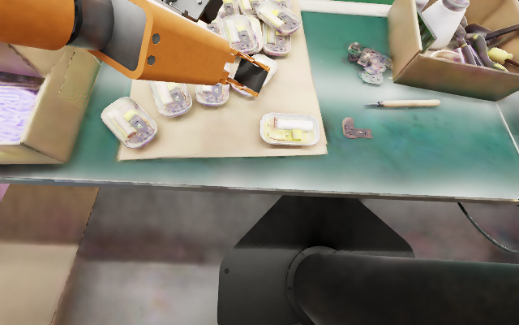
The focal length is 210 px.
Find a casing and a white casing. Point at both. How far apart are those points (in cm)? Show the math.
Casing: at (130, 122), depth ≈ 30.4 cm
White casing: at (290, 123), depth ≈ 31.8 cm
Gap in the image plane ≈ 23.0 cm
Depth gap = 31.8 - 30.4 = 1.4 cm
Total distance = sqrt(gap in the image plane^2 + depth gap^2) = sqrt(23.0^2 + 1.4^2) = 23.0 cm
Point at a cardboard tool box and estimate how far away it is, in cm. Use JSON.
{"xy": [461, 78], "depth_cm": 34.2}
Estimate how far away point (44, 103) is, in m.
0.260
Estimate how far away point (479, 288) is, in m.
0.141
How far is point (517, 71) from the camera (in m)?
0.352
